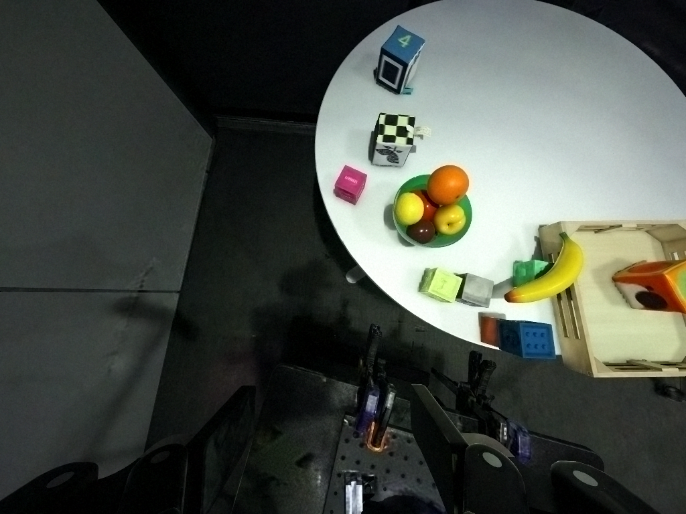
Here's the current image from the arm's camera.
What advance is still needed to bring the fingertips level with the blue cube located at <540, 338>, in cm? 23.7 cm
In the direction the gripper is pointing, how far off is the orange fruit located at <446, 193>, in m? 0.239 m
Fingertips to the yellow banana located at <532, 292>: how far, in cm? 44.1 cm
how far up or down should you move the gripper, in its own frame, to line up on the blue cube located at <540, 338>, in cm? 4.0 cm down
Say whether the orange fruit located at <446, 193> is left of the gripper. no
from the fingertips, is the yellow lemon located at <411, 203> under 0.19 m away no
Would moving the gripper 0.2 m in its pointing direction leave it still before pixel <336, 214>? yes
